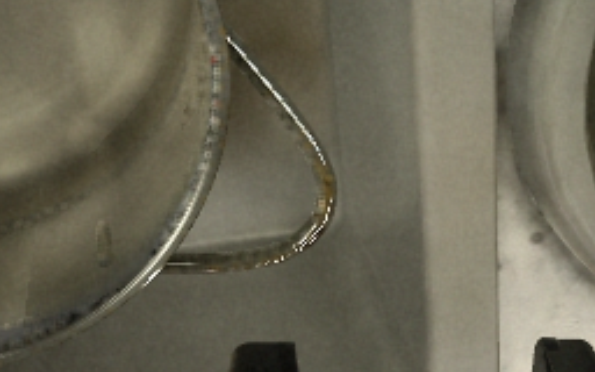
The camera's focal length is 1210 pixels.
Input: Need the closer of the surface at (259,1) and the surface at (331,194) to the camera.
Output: the surface at (331,194)
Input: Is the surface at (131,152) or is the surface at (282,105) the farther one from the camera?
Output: the surface at (131,152)
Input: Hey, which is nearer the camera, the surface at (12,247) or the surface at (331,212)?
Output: the surface at (331,212)
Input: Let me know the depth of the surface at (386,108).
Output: 238mm
